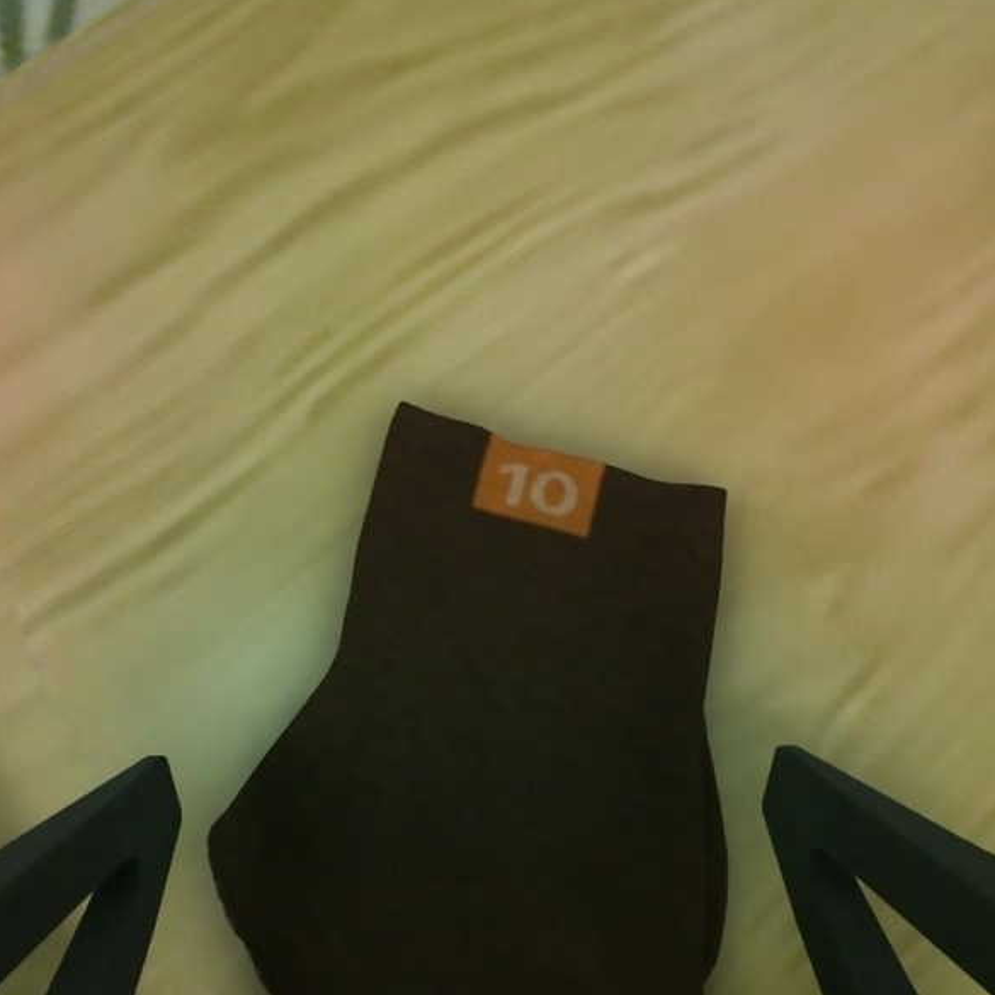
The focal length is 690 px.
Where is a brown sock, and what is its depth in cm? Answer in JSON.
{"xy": [492, 941], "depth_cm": 13.9}
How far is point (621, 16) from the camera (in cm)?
19.3
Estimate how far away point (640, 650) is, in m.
0.150
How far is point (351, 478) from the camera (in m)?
0.168
